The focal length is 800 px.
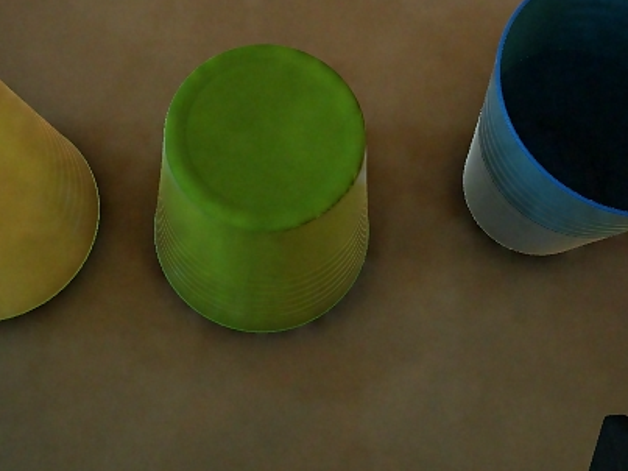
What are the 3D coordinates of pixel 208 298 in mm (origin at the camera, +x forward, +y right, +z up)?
(256, -34, -20)

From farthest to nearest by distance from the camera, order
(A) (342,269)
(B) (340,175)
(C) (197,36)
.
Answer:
(C) (197,36)
(A) (342,269)
(B) (340,175)

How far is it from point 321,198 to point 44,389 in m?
0.13

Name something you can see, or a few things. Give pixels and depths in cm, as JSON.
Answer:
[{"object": "green plastic cup", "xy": [253, 116], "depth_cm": 20.6}, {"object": "blue plastic cup", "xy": [588, 142], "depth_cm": 25.3}]

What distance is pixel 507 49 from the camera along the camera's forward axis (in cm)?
24.2

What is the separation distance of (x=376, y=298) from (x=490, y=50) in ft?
0.36

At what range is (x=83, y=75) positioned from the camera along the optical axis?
11.69 inches

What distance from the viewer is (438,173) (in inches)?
11.66

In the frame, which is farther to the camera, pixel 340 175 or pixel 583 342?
pixel 583 342

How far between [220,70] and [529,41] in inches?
4.06

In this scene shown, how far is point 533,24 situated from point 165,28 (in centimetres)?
13.9

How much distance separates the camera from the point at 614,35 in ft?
0.83

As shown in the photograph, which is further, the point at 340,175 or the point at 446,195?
the point at 446,195

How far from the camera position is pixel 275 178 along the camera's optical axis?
0.20 meters

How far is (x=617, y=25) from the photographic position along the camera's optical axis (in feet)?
0.82

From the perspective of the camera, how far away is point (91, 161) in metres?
0.29

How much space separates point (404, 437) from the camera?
268mm

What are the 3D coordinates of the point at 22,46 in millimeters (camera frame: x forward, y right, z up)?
(298, -109, 71)
